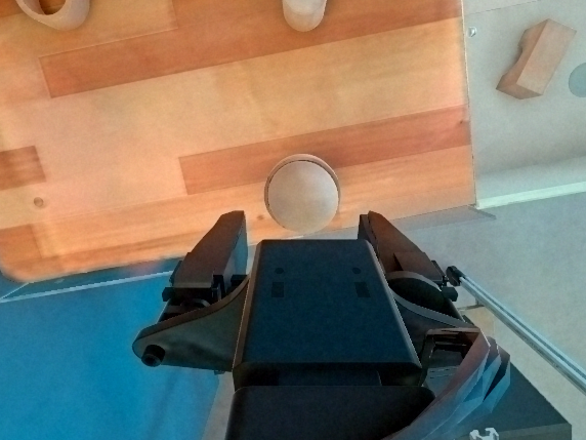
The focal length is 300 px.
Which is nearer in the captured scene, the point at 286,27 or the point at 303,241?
the point at 303,241

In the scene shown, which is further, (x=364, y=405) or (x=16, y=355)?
(x=16, y=355)

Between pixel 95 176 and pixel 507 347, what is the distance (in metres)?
1.09

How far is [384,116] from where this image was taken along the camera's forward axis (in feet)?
0.70

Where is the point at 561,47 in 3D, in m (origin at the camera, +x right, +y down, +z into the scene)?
(0.244, -0.157, 0.255)

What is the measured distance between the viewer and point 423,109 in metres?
0.21

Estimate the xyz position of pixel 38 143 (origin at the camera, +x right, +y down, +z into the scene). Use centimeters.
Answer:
(-19.7, -6.0, 22.4)

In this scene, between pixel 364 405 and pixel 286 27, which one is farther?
pixel 286 27

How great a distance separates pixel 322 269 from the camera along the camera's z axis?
0.06 m

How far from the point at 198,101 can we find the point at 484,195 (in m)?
0.24

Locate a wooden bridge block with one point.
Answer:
(542, 62)

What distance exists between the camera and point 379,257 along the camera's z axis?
109 mm

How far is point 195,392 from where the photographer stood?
0.77m

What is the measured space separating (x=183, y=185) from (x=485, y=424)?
0.52 m

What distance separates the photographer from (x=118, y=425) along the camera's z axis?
0.46 m

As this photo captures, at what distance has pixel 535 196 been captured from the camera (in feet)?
0.75

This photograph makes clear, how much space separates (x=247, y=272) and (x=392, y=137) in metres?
0.68

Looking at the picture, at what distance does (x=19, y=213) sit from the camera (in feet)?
0.79
